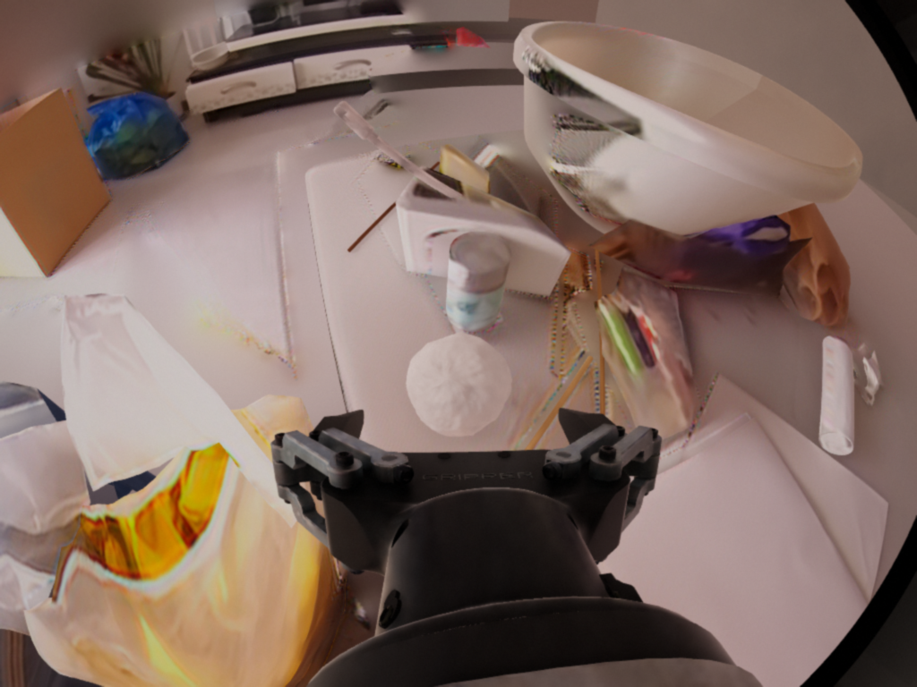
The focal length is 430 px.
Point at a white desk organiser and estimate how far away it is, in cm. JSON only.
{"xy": [429, 208], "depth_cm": 33.4}
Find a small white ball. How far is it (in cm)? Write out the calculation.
Pixel: (439, 375)
Edge pixels: (421, 420), (494, 348)
Apparent size = sqrt((494 - 421)^2 + (420 - 348)^2) = 103 px
True size: about 6.6 cm
Distance from the camera = focal length * true size / apparent size = 430 * 6.6 / 103 = 27.6 cm
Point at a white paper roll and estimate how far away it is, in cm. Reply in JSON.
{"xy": [837, 384], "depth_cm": 29.9}
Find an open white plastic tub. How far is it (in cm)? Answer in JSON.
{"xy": [635, 148], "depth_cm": 26.2}
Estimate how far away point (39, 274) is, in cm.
102.8
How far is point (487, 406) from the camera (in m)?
0.26
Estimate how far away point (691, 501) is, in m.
0.26
